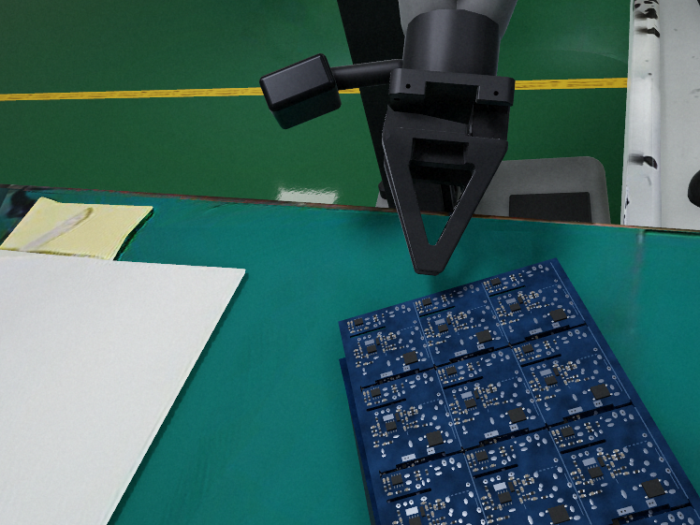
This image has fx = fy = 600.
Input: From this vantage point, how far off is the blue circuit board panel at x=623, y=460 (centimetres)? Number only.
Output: 27.0
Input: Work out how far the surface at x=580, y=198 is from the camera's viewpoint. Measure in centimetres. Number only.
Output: 114.7
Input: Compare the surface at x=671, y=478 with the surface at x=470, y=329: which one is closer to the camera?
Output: surface at x=671, y=478
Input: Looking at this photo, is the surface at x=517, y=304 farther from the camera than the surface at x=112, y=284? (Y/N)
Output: N
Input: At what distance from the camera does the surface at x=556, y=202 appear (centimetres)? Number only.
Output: 115.5
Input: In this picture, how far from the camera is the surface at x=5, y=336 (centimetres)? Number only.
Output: 44.8
